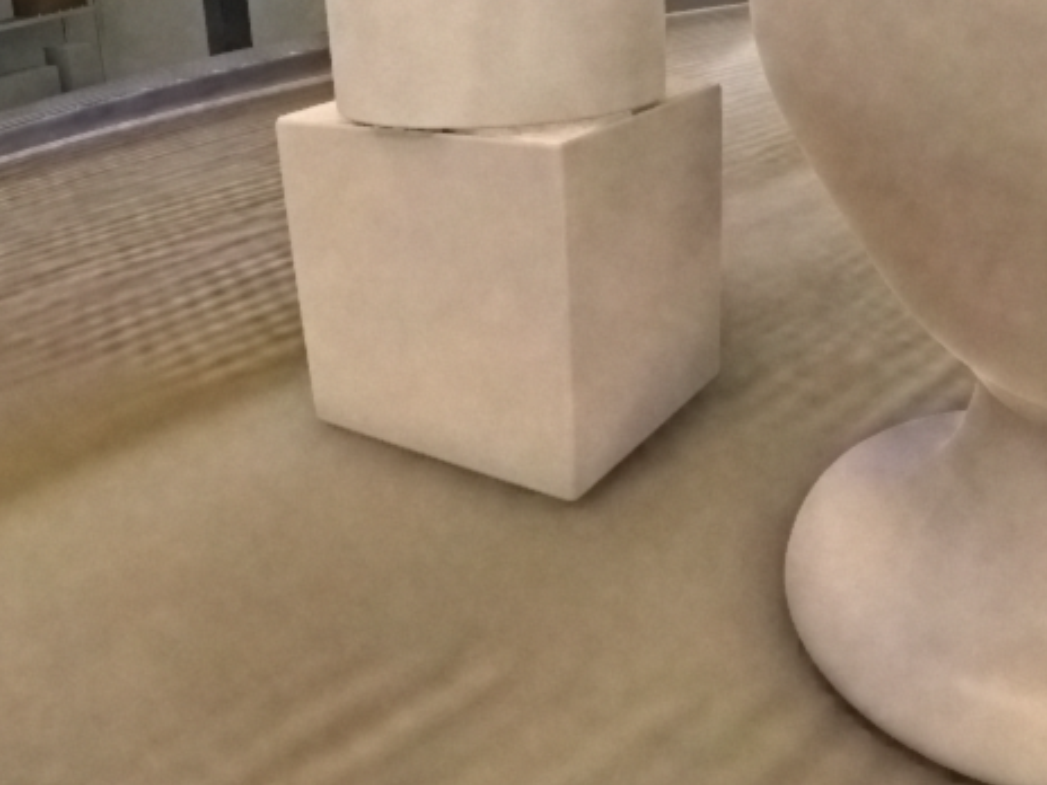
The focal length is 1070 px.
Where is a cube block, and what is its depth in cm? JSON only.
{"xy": [542, 276], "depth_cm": 7.9}
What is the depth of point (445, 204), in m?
0.082
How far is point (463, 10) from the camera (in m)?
0.074
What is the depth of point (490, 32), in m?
0.075
